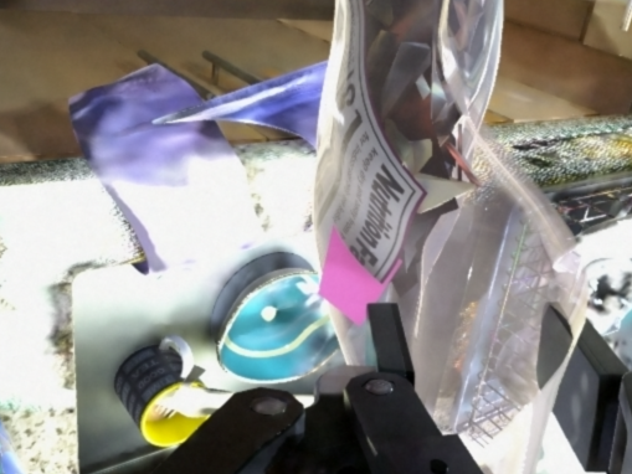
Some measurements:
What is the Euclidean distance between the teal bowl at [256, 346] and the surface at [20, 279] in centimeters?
41.1 centimetres
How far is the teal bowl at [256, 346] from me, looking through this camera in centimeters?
95.3 centimetres
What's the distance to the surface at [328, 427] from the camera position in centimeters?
11.8 centimetres
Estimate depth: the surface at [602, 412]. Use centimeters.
13.0 centimetres
